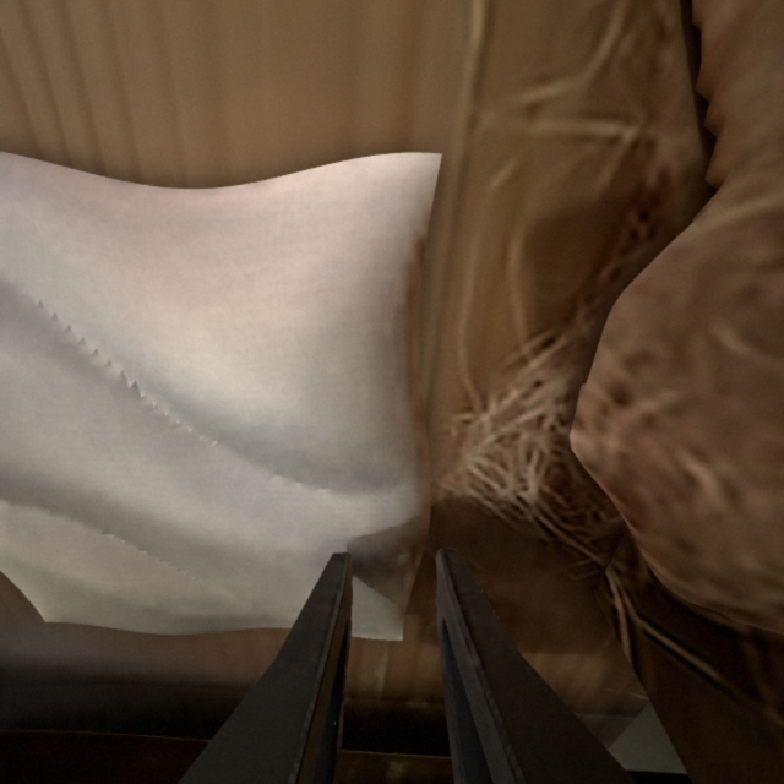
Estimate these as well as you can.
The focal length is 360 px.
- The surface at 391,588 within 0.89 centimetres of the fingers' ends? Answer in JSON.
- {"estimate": false}
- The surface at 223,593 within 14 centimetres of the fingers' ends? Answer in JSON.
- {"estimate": true}
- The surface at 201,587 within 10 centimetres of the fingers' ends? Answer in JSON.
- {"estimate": true}
